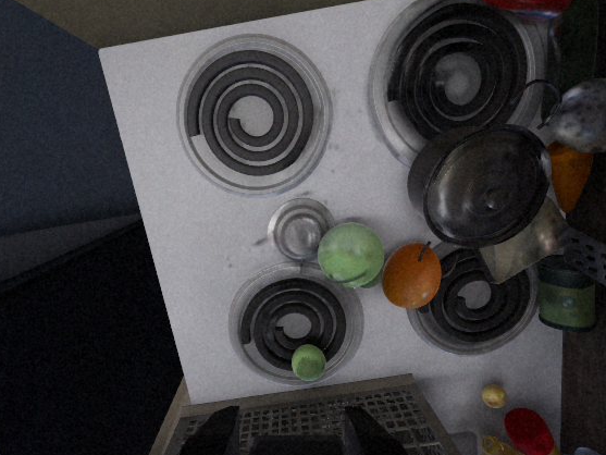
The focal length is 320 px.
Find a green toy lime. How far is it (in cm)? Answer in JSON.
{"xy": [305, 364], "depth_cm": 27.0}
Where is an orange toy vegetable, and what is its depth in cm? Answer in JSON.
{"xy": [424, 282], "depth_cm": 25.0}
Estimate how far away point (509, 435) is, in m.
0.315
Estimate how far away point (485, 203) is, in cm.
23.0
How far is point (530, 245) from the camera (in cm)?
27.5
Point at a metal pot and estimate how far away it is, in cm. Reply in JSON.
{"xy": [424, 160], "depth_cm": 24.6}
